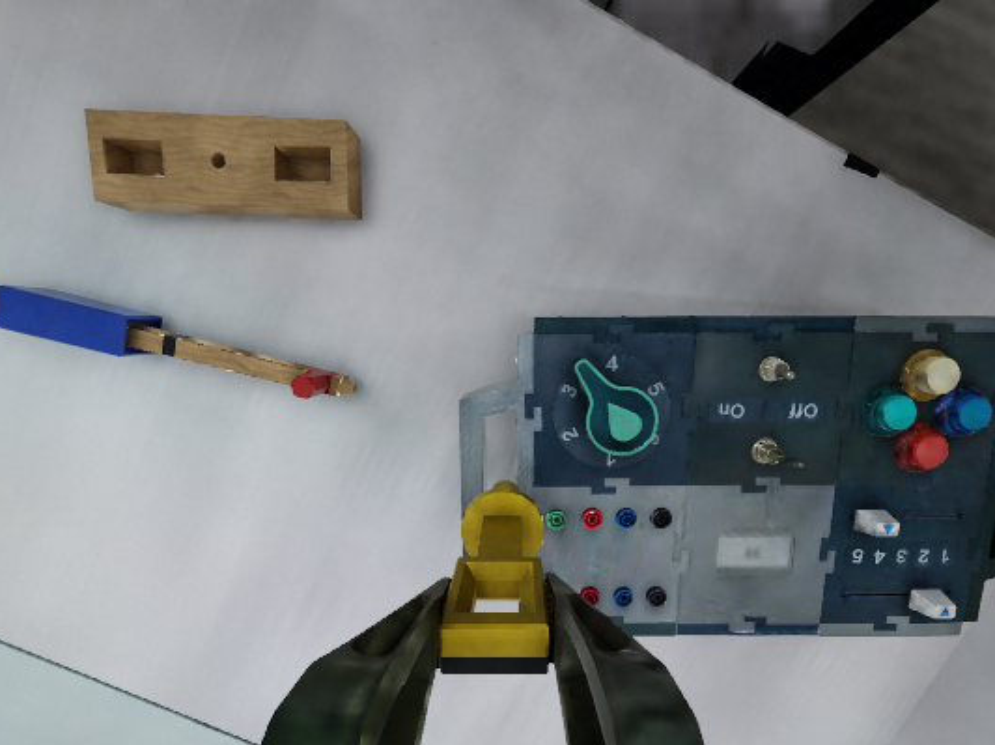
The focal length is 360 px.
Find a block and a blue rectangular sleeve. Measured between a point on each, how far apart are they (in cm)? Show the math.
Block: pixel (322, 168), depth ≈ 29.0 cm
Blue rectangular sleeve: pixel (77, 318), depth ≈ 27.5 cm
Offset in the image plane ≈ 21.5 cm
Depth offset = 29.0 - 27.5 = 1.5 cm
Total distance = √(offset in the image plane² + depth offset²) = √(21.5² + 1.5²) = 21.6 cm
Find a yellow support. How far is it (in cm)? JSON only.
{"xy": [482, 645], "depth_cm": 11.9}
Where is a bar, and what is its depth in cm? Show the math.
Location: (213, 350)
Edges: (127, 333), (356, 389)
Apparent span = √((356 - 127)² + (389 - 333)²) = 236 px
Actual span ≈ 18.2 cm
Distance = focal length × actual span / apparent span = 360 × 18.2 / 236 = 27.8 cm
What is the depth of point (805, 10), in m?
0.394
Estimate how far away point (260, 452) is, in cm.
32.6
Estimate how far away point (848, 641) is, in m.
0.356
